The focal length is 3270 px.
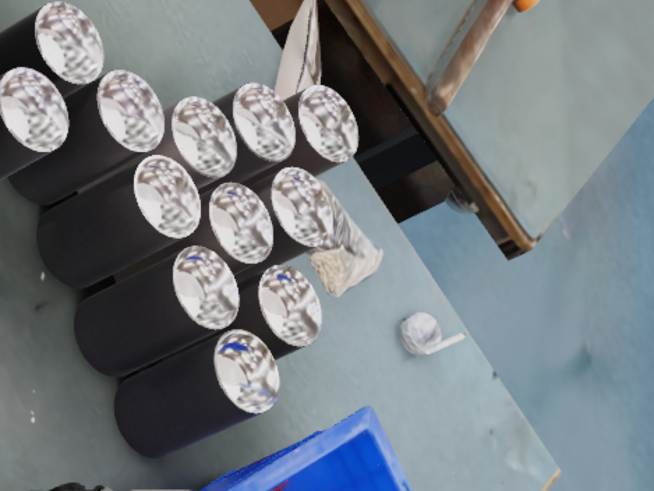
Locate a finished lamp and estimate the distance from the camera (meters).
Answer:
(190,296), 3.322 meters

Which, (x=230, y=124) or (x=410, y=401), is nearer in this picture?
(x=230, y=124)

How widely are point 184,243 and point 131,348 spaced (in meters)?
0.123

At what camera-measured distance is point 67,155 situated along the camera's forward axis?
3312 mm

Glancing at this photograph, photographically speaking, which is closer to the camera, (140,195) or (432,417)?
(140,195)

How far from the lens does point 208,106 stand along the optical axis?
11.120 feet

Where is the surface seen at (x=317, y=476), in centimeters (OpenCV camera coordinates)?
(-1.0, 23.7, 335.5)

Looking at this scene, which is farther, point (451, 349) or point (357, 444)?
point (451, 349)

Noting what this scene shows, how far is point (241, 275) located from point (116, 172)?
0.188 metres

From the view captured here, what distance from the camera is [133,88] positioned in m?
3.333

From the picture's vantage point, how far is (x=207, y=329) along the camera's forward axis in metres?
3.276

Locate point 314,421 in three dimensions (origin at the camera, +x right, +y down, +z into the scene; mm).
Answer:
(-14, 193, 3570)

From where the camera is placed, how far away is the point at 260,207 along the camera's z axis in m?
3.392

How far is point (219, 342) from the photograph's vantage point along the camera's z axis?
10.753 ft

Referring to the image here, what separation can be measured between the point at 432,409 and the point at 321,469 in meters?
0.389

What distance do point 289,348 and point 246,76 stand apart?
445 millimetres

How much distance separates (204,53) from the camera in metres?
3.648

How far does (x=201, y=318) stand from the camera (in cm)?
331.6
